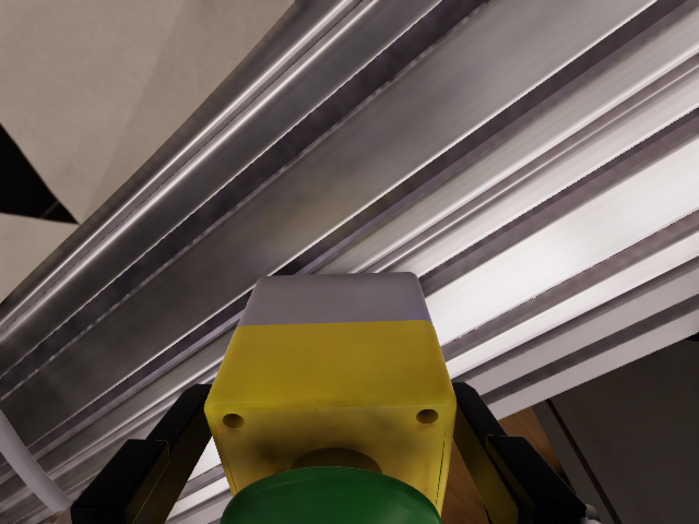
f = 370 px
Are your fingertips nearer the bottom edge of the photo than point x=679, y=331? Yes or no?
Yes.
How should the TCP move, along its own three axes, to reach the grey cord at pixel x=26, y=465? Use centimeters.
15.6 cm to the left, then 5.7 cm down, then 4.3 cm forward.
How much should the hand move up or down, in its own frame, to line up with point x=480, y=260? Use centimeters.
4.9 cm up.
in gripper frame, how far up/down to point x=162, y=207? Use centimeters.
7.1 cm up.
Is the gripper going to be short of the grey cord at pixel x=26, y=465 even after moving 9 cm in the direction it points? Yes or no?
No.
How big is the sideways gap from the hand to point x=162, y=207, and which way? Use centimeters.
6.8 cm to the left.
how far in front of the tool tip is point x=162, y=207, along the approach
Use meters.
0.022 m.
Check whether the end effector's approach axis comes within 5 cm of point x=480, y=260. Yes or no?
No.
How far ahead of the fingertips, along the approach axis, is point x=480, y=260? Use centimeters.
3.1 cm.
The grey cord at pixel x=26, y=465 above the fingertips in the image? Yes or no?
No.
